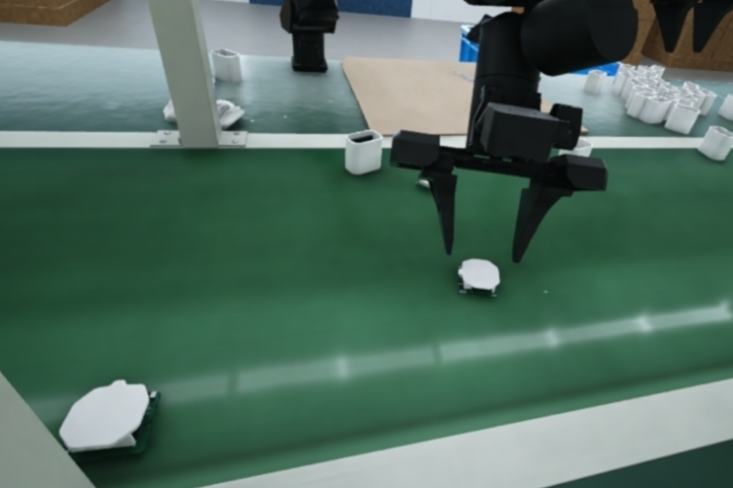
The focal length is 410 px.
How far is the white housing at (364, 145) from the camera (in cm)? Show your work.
Physical size ≈ 5.1 cm
Opposite edges: (364, 131), (364, 172)
Size in pixels = 172 - 131 = 41 px
Depth = focal length × physical size / size in pixels = 410 × 5.1 / 41 = 51.0 cm
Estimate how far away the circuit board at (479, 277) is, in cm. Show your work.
Physical size ≈ 3.7 cm
Opposite edges: (457, 275), (499, 280)
Size in pixels = √((499 - 457)² + (280 - 275)²) = 42 px
Depth = focal length × physical size / size in pixels = 410 × 3.7 / 42 = 36.1 cm
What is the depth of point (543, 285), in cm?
39.2
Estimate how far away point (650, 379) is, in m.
0.322
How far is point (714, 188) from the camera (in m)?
0.608
